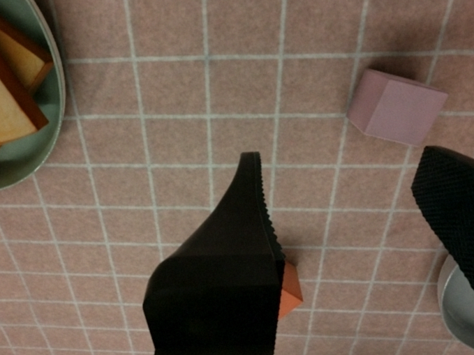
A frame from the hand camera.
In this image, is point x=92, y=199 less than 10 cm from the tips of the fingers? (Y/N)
N

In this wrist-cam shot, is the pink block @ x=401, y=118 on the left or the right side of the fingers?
Right

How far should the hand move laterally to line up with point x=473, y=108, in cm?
Right: 11.8 cm

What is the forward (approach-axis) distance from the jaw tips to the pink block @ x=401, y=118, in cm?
5.7 cm

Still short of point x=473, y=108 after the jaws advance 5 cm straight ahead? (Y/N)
Y

